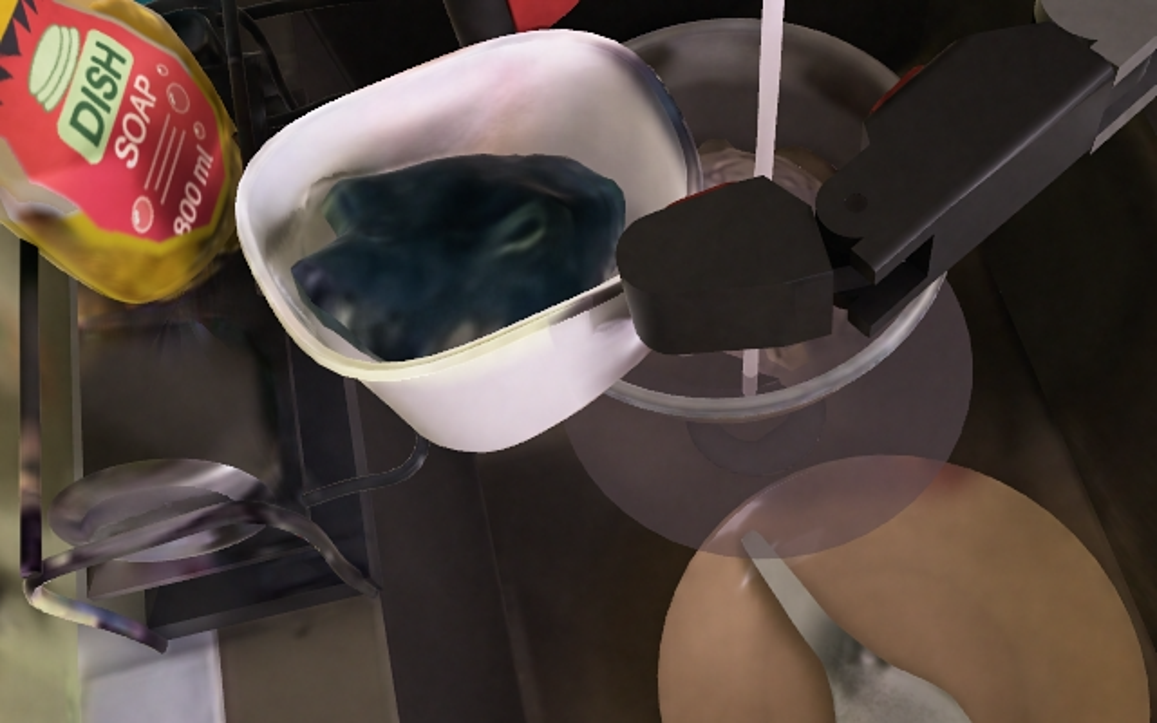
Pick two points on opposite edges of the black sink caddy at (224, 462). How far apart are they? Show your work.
True size: about 16.0 cm
Opposite edges: (222, 245), (226, 626)
Apparent size = sqrt((226 - 222)^2 + (626 - 245)^2) = 381 px
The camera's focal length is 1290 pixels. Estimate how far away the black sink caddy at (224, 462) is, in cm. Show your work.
Depth = focal length * true size / apparent size = 1290 * 16.0 / 381 = 54.2 cm
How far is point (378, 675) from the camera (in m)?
0.527
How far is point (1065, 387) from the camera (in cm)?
72.6
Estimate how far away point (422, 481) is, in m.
0.659
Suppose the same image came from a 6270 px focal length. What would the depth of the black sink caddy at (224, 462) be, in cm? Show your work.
Depth = focal length * true size / apparent size = 6270 * 16.0 / 381 = 263.3 cm
